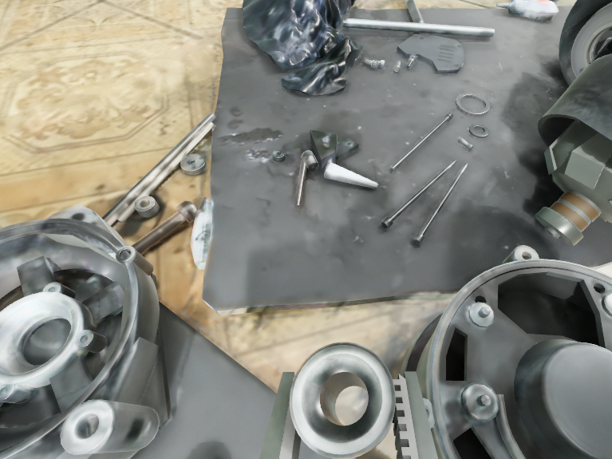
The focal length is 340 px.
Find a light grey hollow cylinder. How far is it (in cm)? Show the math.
Position in the image: (361, 437)
Edge pixels: (289, 400), (395, 400)
Size in the image = 395 − 289 = 106 px
Real size ≈ 2.6 cm
Depth = focal length × real size / size in the image = 340 × 2.6 / 106 = 8.3 cm
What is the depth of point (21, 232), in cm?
21.7
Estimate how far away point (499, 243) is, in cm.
27.4
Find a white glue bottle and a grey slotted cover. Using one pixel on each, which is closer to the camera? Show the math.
White glue bottle: pixel (543, 12), depth ≈ 46.6 cm
Grey slotted cover: pixel (453, 61), depth ≈ 40.2 cm
Comparison: 40.2 < 46.6
Closer to the camera: grey slotted cover
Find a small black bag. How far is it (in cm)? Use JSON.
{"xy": [320, 85], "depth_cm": 35.8}
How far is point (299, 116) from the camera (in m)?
0.343
